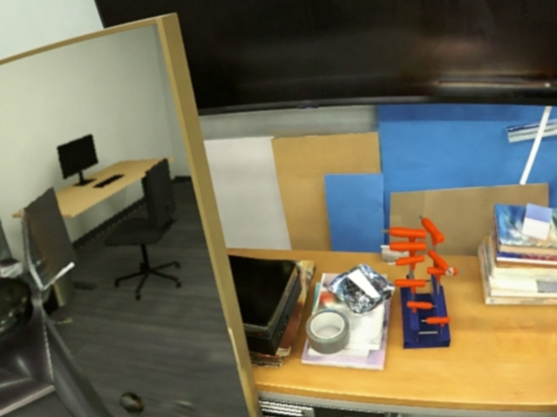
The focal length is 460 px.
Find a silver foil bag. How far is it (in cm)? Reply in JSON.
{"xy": [376, 291], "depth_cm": 113.9}
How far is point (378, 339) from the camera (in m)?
1.05
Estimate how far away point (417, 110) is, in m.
1.36
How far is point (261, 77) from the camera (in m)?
1.26
